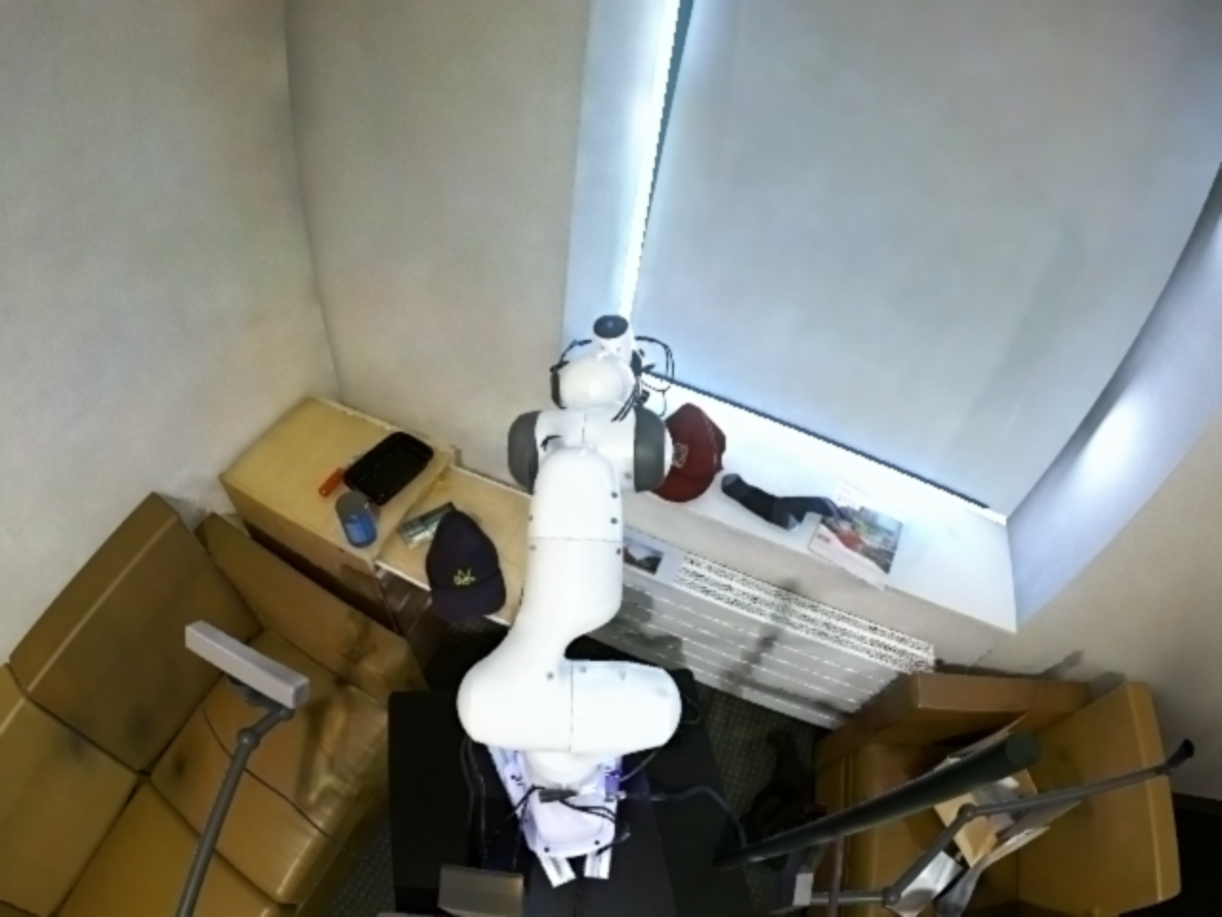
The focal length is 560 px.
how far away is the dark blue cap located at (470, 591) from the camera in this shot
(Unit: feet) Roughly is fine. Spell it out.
Four feet
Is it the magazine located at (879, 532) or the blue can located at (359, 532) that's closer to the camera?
The blue can
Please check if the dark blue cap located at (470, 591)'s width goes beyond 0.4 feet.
Yep
